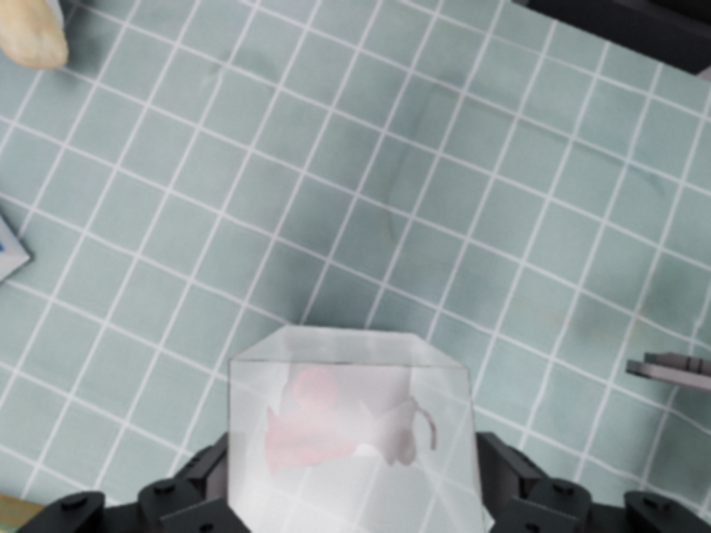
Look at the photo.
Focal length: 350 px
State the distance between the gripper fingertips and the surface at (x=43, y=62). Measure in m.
Distance from the claw tips to the surface at (x=43, y=62) is estimated at 0.270m.

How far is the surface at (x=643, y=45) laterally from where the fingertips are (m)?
The side offset from the fingertips to the surface at (x=643, y=45) works out to 0.218m right.

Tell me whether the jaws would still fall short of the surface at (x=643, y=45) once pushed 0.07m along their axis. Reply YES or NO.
YES

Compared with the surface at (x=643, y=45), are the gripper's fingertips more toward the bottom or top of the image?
The gripper's fingertips are nearer the bottom of the image than the surface at (x=643, y=45).

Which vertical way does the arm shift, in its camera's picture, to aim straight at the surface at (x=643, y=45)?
To point straight at the surface at (x=643, y=45), the robot's hand shifts in its camera picture up.

